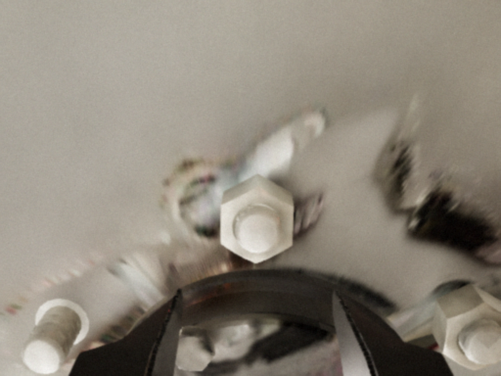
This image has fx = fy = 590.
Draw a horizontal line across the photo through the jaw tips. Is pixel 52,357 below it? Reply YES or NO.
YES.
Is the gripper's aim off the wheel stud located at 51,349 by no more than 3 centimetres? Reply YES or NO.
NO
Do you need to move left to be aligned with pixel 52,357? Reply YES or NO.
YES
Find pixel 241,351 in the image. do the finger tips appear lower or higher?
The finger tips are higher in the image.
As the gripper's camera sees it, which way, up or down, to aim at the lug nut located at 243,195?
That's a move up.
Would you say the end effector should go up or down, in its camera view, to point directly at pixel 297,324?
In the picture, down.
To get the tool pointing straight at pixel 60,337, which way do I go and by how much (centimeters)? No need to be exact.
Move 6 centimetres to the left and 3 centimetres down.
